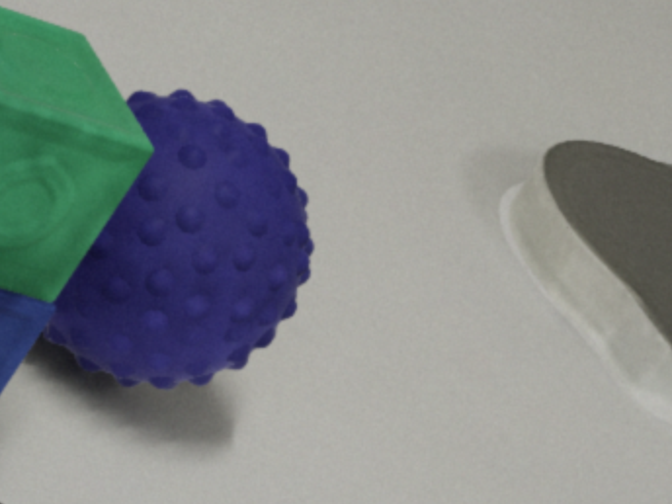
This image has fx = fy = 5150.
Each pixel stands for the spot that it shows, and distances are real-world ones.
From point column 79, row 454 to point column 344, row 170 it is 0.3m.
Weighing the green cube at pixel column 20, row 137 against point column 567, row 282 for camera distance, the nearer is the green cube at pixel column 20, row 137.
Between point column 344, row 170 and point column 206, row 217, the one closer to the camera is point column 206, row 217.
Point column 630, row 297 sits 1.7m from the camera.
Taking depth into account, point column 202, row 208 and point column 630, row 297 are 0.3m apart.
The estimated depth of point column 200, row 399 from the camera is 1.5m.
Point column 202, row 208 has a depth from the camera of 1.4m.
